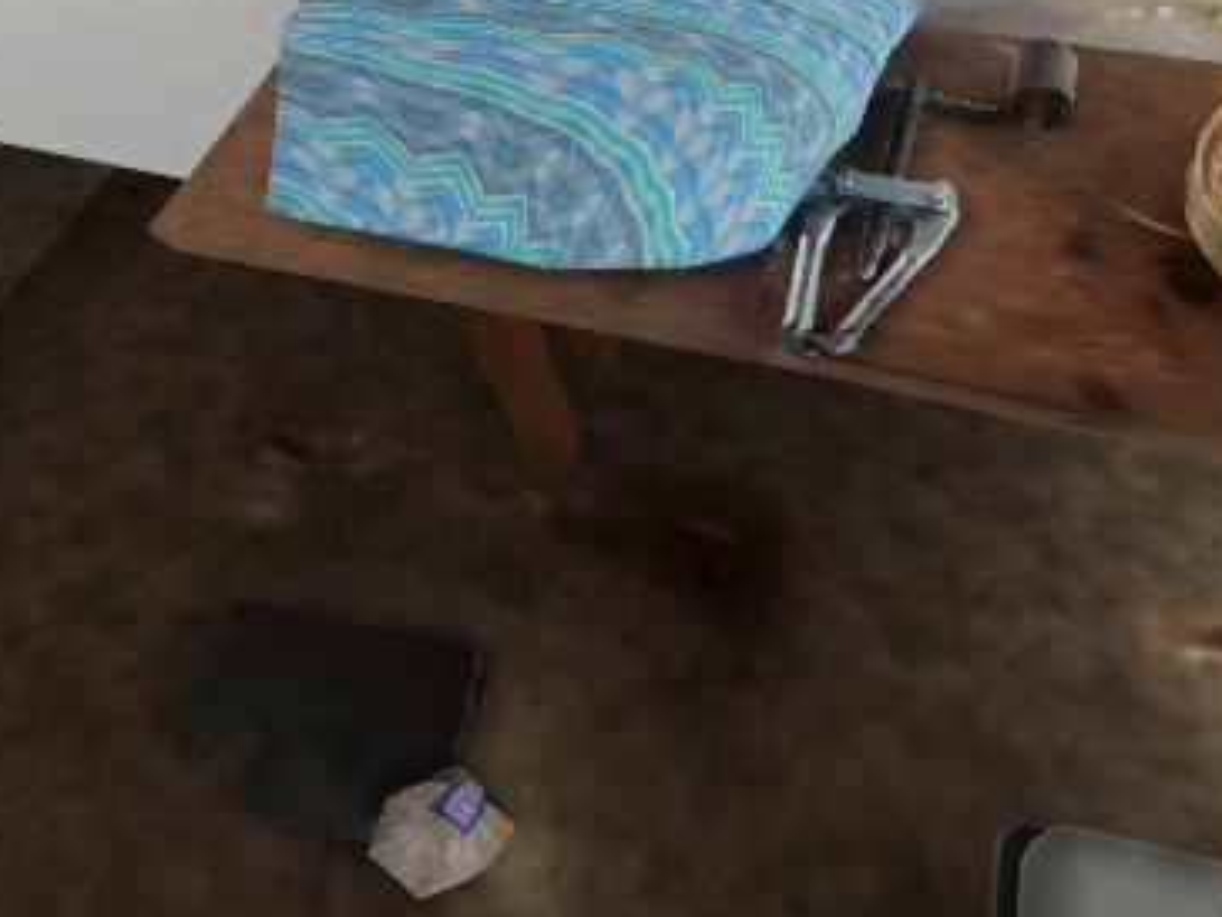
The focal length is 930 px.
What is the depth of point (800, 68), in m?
0.595
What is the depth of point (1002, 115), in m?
0.689
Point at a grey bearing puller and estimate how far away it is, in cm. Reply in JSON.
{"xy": [847, 189], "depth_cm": 63.3}
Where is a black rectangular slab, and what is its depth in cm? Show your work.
Position in the image: (384, 717)
Endpoints: (275, 710), (456, 753)
Apparent span = √((456 - 275)² + (753 - 710)²) = 186 px
Actual span ≈ 20.2 cm
Depth = focal length · actual span / apparent span = 930 · 20.2 / 186 = 101.0 cm
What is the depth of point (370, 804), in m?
0.912
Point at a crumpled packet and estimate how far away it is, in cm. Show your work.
Position in the image: (438, 844)
Endpoints: (399, 794), (478, 873)
Apparent span = √((478 - 399)² + (873 - 794)²) = 112 px
Actual span ≈ 10.6 cm
Depth = focal length · actual span / apparent span = 930 · 10.6 / 112 = 88.0 cm
